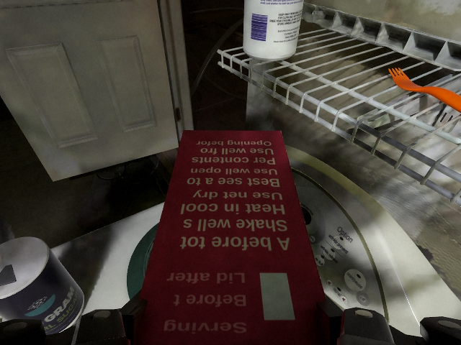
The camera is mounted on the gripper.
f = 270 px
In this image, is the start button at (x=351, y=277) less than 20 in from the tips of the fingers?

yes

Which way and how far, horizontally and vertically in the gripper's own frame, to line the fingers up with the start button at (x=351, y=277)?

right: 6.8 in, down: 2.5 in

